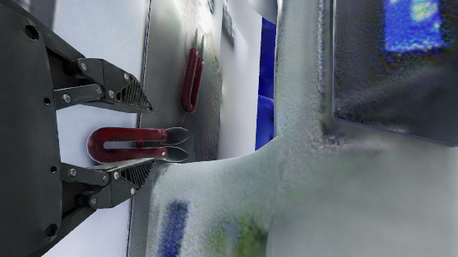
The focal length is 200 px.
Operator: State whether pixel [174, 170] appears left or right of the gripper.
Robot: right
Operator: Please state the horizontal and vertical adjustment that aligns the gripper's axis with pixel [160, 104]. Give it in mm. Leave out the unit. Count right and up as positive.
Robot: (1, 41)
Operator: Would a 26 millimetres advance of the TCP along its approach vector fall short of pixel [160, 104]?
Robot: Yes.
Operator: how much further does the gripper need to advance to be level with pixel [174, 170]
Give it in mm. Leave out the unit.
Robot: 24
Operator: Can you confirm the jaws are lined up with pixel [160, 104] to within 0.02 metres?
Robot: No.
